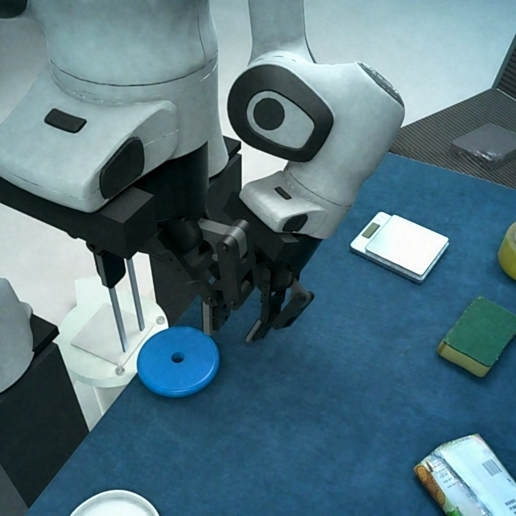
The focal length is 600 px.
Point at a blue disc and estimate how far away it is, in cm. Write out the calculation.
Location: (160, 360)
Opposite edges: (136, 361), (219, 361)
Size in the image = 219 - 136 = 83 px
Real size ~ 10.5 cm
Depth = focal length * real size / size in the image = 600 * 10.5 / 83 = 75.9 cm
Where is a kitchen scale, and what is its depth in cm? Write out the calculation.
Location: (389, 245)
Opposite edges: (365, 227), (436, 262)
Size in the image = sqrt((436 - 365)**2 + (262 - 227)**2) = 79 px
Real size ~ 12.3 cm
Depth = focal length * real size / size in the image = 600 * 12.3 / 79 = 93.4 cm
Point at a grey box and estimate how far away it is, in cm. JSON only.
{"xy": [487, 153], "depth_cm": 152.0}
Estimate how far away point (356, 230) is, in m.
0.968
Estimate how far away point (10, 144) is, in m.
0.285
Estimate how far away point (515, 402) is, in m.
0.748
